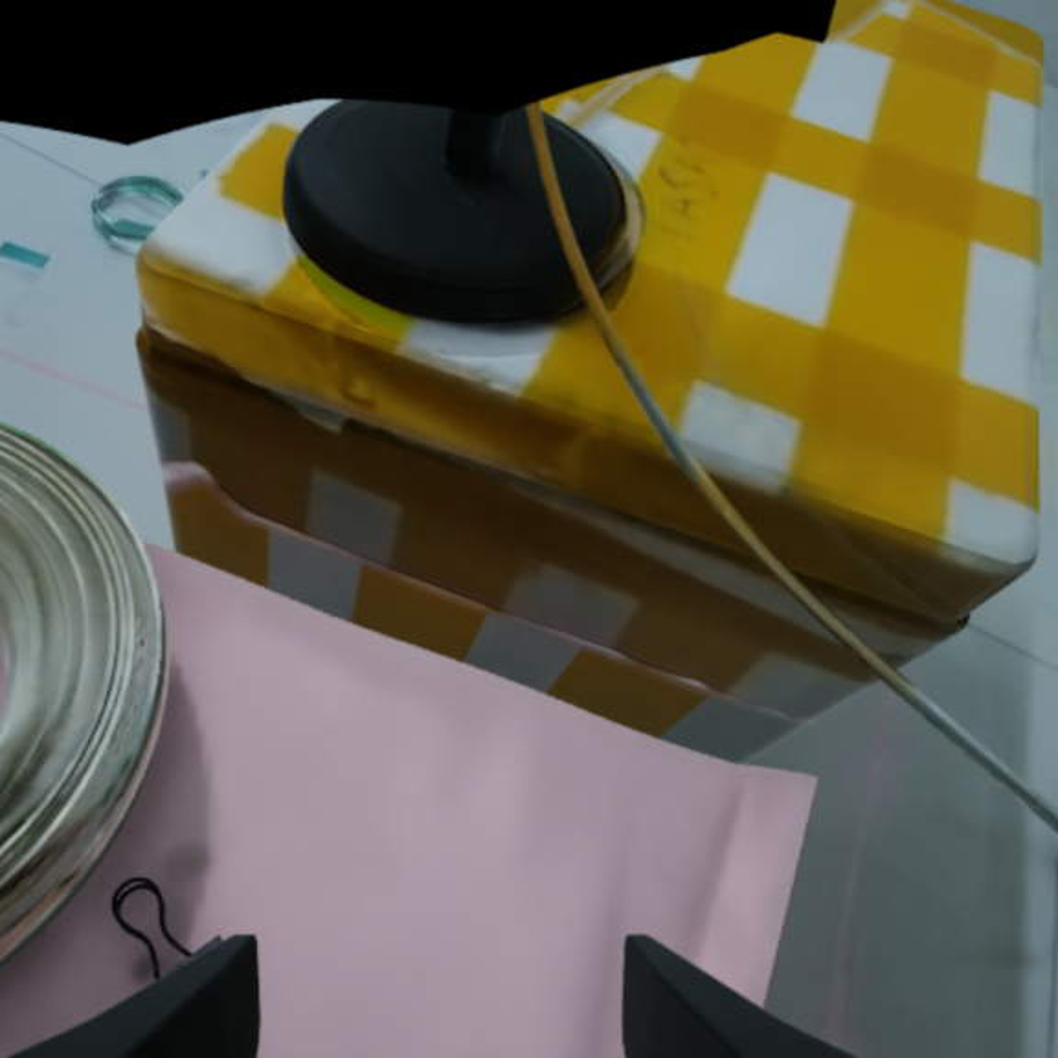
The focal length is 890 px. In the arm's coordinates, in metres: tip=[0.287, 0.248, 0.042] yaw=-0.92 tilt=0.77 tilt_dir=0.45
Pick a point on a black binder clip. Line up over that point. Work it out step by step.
Black binder clip: pixel (114, 899)
Where the gripper would land: (354, 1046)
Offset right in the picture ~ -0.056 m
Offset up in the picture ~ 0.027 m
Picture right, in the arm's axes = (cos(yaw), sin(yaw)) = (cos(-0.92), sin(-0.92)) = (0.606, -0.796)
Picture up, in the arm's axes = (-sin(yaw), cos(yaw)) = (0.796, 0.606)
Move = offset right * picture right + offset up * picture up = -0.056 * (0.606, -0.796) + 0.027 * (0.796, 0.606) = (-0.012, 0.061) m
Goal = tip + move = (0.287, 0.248) + (-0.012, 0.061) = (0.275, 0.309) m
Length of the move = sqrt((-0.012)**2 + 0.061**2) = 0.062 m
Lined up before moving (within 0.02 m)? 0.062 >= 0.02, so no
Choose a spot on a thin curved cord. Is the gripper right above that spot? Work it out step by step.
Thin curved cord: pixel (684, 456)
Where the gripper would land: (354, 1046)
Offset right in the picture ~ 0.050 m
Offset up in the picture ~ 0.097 m
Picture right, in the arm's axes = (cos(yaw), sin(yaw)) = (cos(-0.92), sin(-0.92)) = (0.606, -0.796)
Picture up, in the arm's axes = (-sin(yaw), cos(yaw)) = (0.796, 0.606)
Move = offset right * picture right + offset up * picture up = 0.050 * (0.606, -0.796) + 0.097 * (0.796, 0.606) = (0.108, 0.019) m
Goal = tip + move = (0.287, 0.248) + (0.108, 0.019) = (0.395, 0.267) m
Length of the move = sqrt(0.108**2 + 0.019**2) = 0.110 m
Lined up (within 0.02 m)? 0.110 >= 0.02, so no
